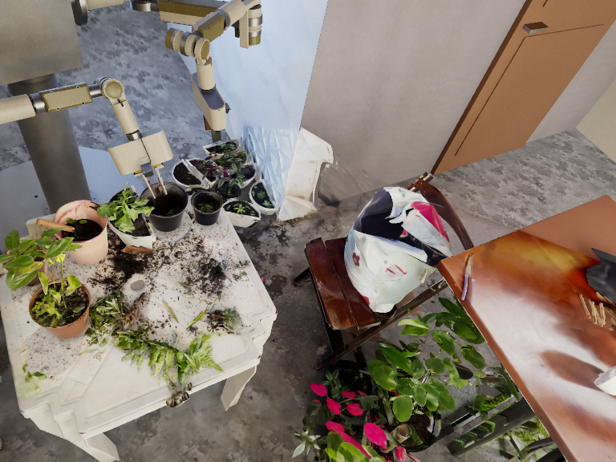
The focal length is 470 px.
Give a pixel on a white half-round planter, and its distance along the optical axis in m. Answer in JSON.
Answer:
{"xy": [261, 198], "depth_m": 2.485}

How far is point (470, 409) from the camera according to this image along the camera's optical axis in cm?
170.2

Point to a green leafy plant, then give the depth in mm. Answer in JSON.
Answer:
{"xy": [130, 216], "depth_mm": 1352}

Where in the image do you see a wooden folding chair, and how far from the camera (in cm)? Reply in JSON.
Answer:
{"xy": [327, 277], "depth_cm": 188.4}

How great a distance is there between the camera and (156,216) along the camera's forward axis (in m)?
1.427

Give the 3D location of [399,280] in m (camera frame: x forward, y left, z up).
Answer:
(1.723, -0.335, -0.180)

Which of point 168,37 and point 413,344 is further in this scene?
point 413,344

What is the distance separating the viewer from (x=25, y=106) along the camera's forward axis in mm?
1105

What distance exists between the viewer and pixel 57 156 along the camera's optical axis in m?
1.597

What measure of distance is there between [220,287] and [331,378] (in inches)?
28.35

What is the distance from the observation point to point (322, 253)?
1.945 metres

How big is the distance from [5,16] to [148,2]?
41.4 cm

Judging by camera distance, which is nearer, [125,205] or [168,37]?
[168,37]

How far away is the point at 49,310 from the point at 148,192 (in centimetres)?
46.6

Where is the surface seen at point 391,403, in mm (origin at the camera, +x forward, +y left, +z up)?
(1810, -322, -663)

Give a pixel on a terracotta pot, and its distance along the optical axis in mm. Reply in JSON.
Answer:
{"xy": [48, 314], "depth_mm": 1177}

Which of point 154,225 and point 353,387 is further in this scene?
point 353,387

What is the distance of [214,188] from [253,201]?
212mm

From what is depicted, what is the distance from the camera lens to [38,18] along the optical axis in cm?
124.6

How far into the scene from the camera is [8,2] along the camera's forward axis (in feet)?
3.858

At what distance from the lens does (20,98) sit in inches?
43.45

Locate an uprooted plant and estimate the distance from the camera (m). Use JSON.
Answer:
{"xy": [116, 315], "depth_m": 1.313}
